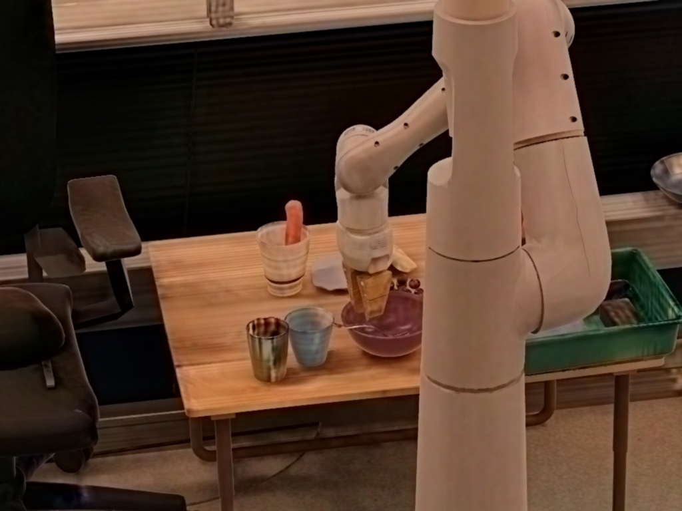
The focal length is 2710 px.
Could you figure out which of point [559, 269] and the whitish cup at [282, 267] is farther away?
whitish cup at [282, 267]
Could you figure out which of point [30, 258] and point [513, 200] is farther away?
point [30, 258]
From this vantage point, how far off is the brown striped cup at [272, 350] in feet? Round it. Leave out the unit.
14
